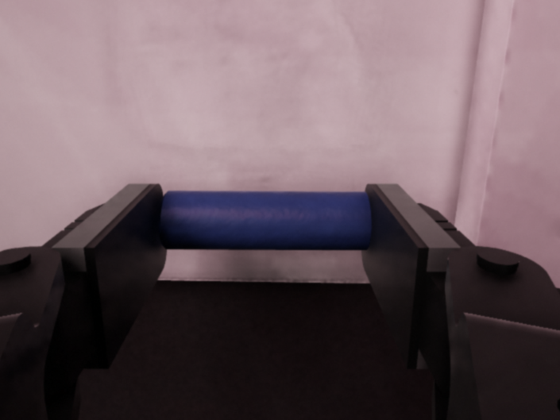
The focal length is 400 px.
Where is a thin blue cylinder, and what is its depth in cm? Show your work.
Pixel: (179, 225)
Opposite edges: (159, 220), (371, 220)
Span in the image = 371 - 159 = 212 px
Real span: about 4.8 cm
Distance = focal length * real span / span in the image = 400 * 4.8 / 212 = 9.1 cm
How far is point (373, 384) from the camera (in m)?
0.15
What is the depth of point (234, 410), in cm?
15.3
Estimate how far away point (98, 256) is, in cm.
6.4
